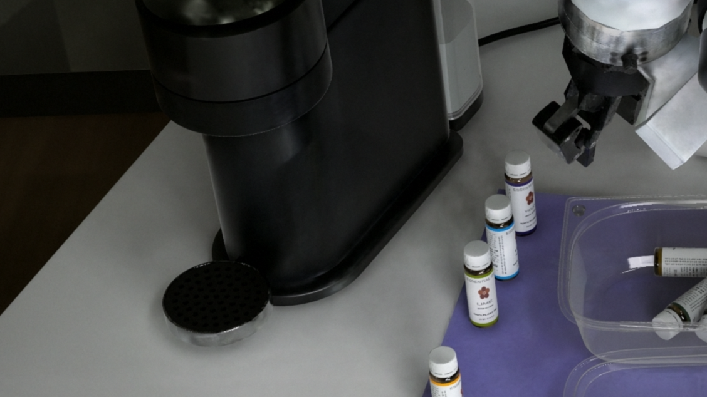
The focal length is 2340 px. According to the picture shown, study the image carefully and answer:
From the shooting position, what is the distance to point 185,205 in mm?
2074

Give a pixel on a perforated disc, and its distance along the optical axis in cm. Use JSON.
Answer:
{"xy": [206, 307], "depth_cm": 191.4}

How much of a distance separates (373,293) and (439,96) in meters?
0.197

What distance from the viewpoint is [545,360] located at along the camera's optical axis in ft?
6.128

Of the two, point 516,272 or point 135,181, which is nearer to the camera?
point 516,272

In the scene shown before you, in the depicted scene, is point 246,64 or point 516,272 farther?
point 516,272

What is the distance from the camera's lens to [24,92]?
3414 millimetres

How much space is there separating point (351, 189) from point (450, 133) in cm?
17.5

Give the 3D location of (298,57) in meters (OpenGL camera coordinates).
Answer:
(-0.042, 0.108, -1.795)

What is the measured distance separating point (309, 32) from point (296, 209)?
6.91 inches

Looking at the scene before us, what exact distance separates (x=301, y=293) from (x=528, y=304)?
0.189 meters

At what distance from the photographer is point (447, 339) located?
1901 millimetres

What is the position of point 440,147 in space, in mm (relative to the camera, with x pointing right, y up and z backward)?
(77, 45, -2067)

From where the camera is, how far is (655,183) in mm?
2022

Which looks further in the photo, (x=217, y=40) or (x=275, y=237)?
(x=275, y=237)

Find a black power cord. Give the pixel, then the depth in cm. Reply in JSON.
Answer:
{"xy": [506, 33], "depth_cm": 219.7}

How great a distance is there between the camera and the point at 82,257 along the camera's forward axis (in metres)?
2.036

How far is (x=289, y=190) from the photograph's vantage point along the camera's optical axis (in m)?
1.894

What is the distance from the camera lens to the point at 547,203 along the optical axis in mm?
2013
